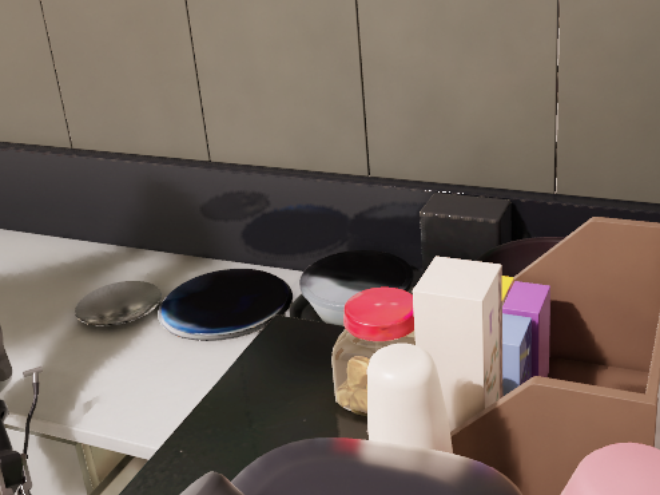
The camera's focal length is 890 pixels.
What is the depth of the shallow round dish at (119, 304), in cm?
139.6
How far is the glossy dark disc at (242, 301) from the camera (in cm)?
141.0
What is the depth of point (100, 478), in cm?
126.0
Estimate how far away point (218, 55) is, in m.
1.453
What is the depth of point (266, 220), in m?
1.517
